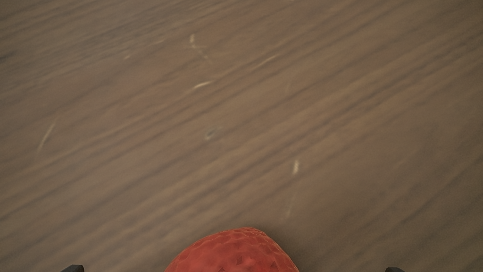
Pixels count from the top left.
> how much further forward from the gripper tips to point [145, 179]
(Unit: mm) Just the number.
59
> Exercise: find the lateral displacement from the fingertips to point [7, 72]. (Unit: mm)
left by 96
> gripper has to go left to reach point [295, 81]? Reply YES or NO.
NO
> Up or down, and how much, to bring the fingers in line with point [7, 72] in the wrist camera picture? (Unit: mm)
up by 27
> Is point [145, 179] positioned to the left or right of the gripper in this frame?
left
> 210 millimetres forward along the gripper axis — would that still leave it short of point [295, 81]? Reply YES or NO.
NO
